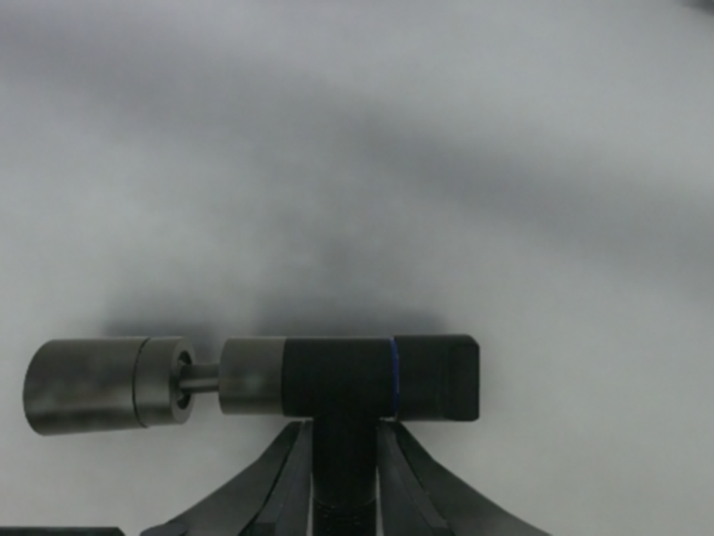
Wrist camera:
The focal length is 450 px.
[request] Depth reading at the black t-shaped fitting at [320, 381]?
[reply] 128 millimeters
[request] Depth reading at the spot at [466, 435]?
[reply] 167 millimeters
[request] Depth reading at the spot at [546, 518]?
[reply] 165 millimeters
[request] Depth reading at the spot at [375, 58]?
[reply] 181 millimeters
